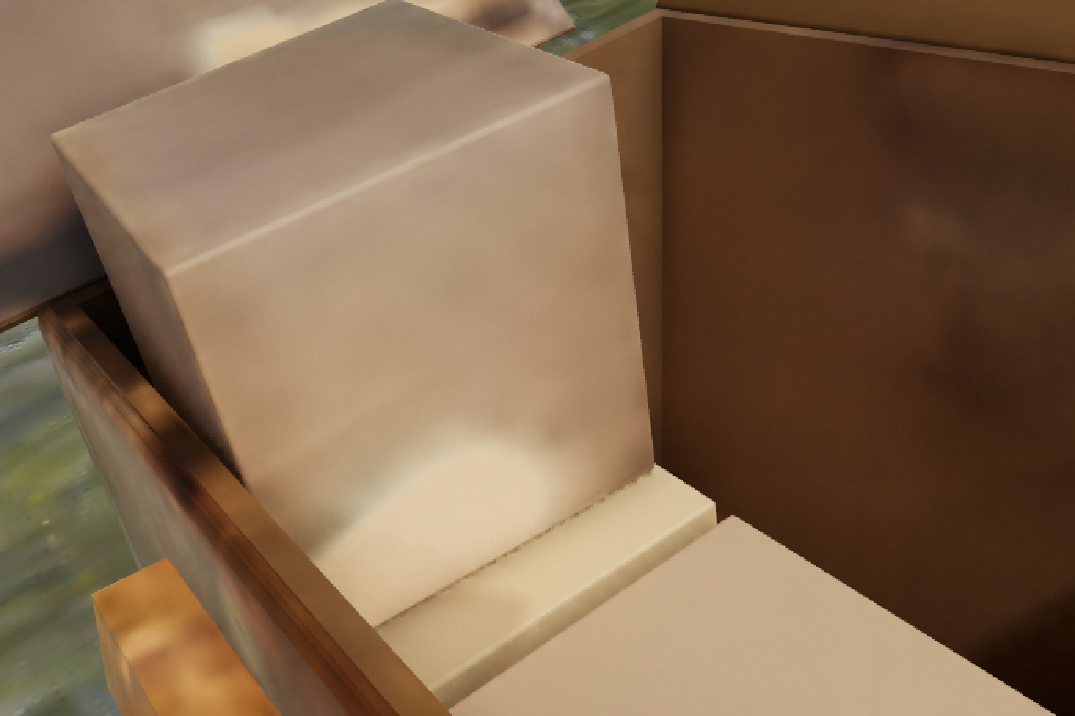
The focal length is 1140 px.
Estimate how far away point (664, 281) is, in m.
0.237
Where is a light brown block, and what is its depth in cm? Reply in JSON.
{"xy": [471, 385], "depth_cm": 14.1}
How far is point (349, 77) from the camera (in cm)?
14.9
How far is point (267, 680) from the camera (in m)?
0.127
